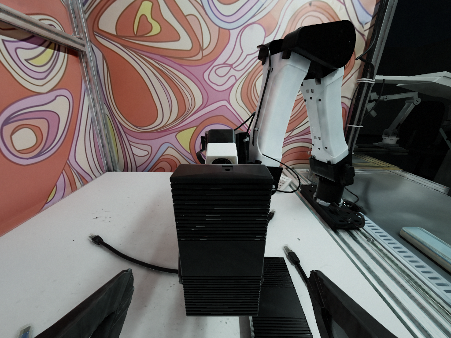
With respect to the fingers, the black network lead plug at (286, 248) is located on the right.
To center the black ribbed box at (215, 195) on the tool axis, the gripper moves 0.4 centimeters to the left and 2.8 centimeters up.
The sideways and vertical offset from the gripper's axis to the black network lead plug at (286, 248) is 12.2 centimeters to the right and 17.9 centimeters down.
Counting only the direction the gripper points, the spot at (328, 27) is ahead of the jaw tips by 24.0 centimeters.
